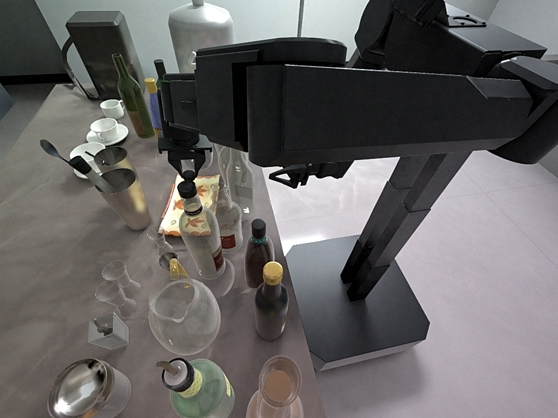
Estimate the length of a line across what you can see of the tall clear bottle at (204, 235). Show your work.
Actual size ≈ 7.4 cm
Edge pixels: (184, 242), (219, 230)
Size in the image = √((219 − 184)² + (242 − 230)²) = 37 px
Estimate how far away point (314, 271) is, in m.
1.42
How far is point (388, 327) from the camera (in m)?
1.25
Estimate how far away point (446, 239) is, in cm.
188.3
